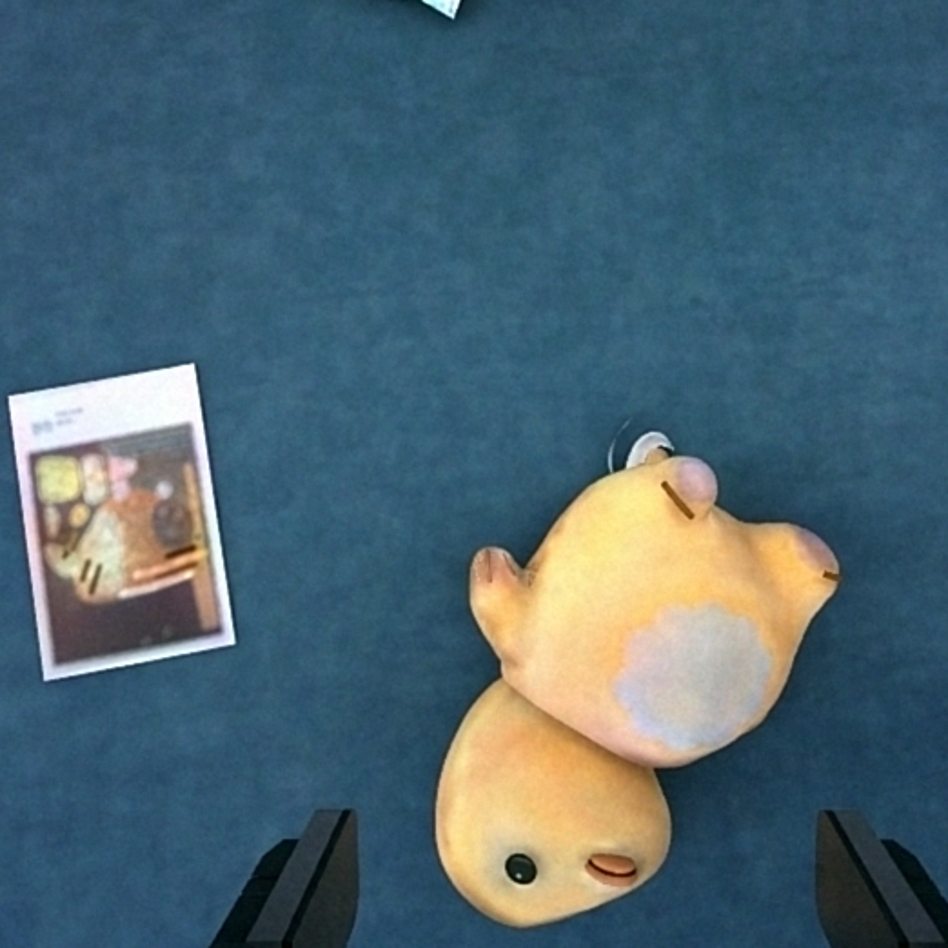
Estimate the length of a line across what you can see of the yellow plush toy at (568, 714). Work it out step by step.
Physical size: about 19.2 cm
Opposite edges: (455, 887), (717, 488)
Size in the image = sqrt((717 - 455)^2 + (887 - 488)^2) = 477 px
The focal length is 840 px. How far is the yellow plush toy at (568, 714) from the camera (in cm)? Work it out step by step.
Distance from the camera = focal length * physical size / size in the image = 840 * 19.2 / 477 = 33.8 cm
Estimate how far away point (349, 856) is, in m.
0.15
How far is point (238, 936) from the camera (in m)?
0.12
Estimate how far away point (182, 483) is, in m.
0.42
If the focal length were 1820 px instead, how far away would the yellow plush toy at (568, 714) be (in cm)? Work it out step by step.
Distance from the camera = focal length * physical size / size in the image = 1820 * 19.2 / 477 = 73.3 cm
